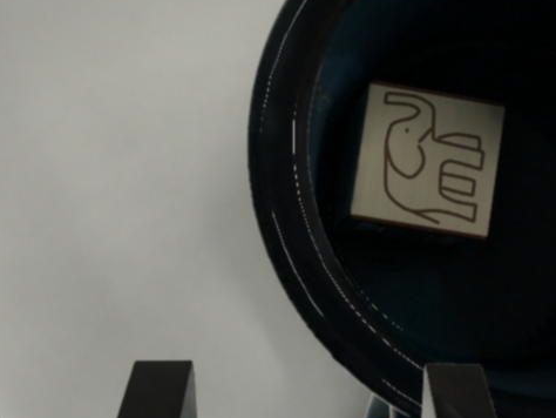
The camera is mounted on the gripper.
Need depth of the spot at (319, 93) from the camera. I need it in cm. The distance from the camera to the spot at (319, 93) comes out to 19.2 cm.
What distance separates the spot at (533, 400) from the camera? I need it in cm. The distance between the lens and the spot at (533, 400) is 16.9 cm.
Please tell me whether the spot at (69, 86) or the spot at (180, 408) is farther from the camera. Between the spot at (180, 408) and the spot at (69, 86), the one that lies farther from the camera is the spot at (69, 86).
How distant is the spot at (180, 408) from the spot at (69, 86)? I need it in cm. distance from the spot at (69, 86) to the spot at (180, 408) is roughly 16.6 cm
farther from camera: the spot at (269, 127) than the spot at (344, 193)? True or false? False.
